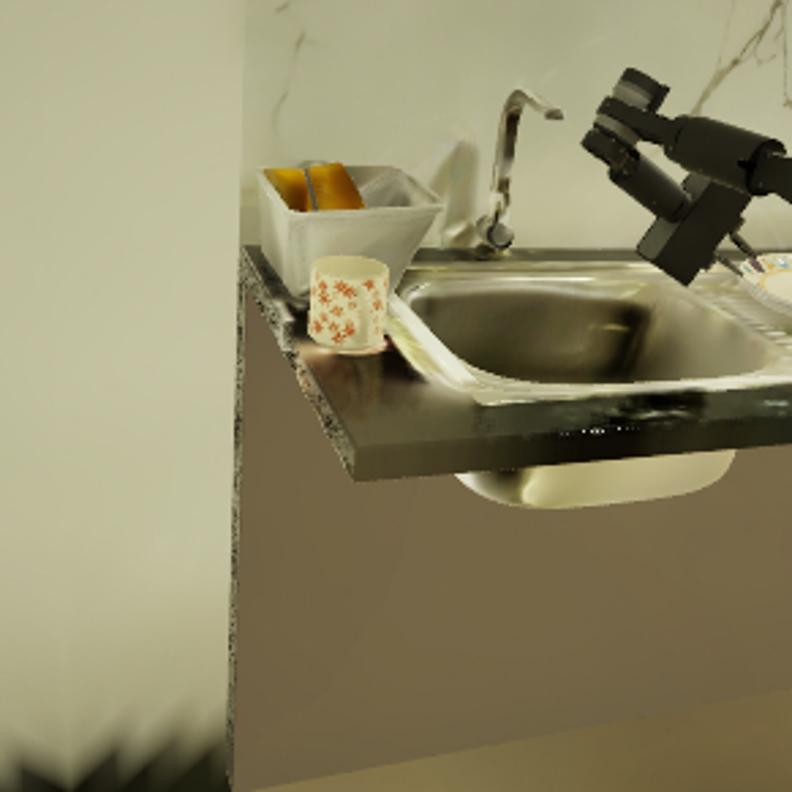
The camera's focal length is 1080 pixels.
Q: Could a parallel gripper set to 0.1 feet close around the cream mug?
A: No
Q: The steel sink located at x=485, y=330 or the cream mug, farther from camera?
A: My answer is the steel sink.
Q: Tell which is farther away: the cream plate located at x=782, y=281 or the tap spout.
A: The cream plate, I'd say.
